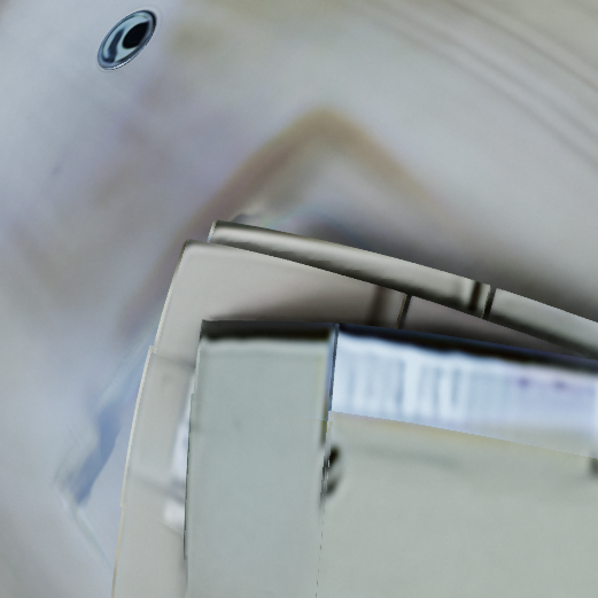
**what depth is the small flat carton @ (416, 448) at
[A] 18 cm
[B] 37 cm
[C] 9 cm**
A

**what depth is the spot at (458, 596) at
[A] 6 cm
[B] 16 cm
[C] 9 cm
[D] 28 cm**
B

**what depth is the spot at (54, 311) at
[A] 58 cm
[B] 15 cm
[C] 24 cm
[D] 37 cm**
D

